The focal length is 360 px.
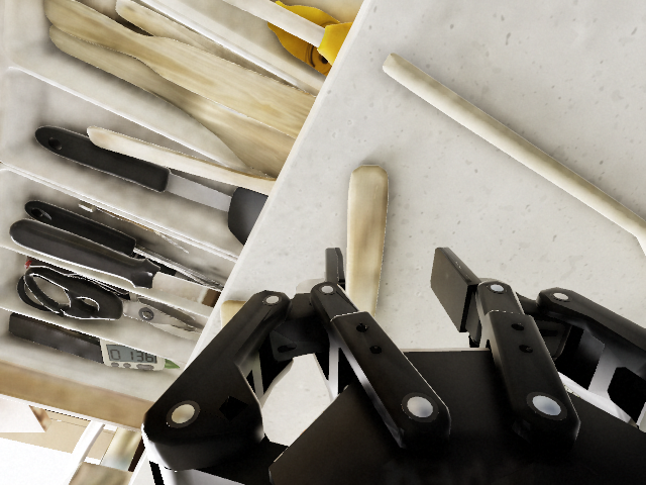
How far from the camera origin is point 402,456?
67 millimetres

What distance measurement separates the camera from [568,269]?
0.254 meters

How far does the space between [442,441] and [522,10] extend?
0.197m

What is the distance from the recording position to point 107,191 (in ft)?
1.156

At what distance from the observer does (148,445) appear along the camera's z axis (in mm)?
70

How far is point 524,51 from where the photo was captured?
18.1 cm

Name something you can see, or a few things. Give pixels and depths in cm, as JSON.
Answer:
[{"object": "pale wooden spoon", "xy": [508, 144], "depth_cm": 19.5}, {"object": "kitchen shears", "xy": [77, 291], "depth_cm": 40.8}, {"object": "utensil drawer", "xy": [38, 384], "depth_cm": 45.2}]

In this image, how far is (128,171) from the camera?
13.84 inches

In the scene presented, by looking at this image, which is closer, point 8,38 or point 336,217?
point 336,217

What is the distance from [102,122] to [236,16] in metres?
0.166

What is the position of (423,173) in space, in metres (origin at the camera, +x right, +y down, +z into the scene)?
(0.060, -0.042, 0.214)

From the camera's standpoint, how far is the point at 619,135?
20.4 cm

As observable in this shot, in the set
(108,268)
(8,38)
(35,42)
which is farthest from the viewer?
(108,268)

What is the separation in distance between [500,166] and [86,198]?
1.170 feet

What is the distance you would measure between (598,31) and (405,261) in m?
0.159

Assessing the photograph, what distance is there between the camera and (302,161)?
0.685 ft

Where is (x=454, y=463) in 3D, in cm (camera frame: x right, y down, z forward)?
(2.5, 4.1, 6.6)

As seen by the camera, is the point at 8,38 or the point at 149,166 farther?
the point at 149,166
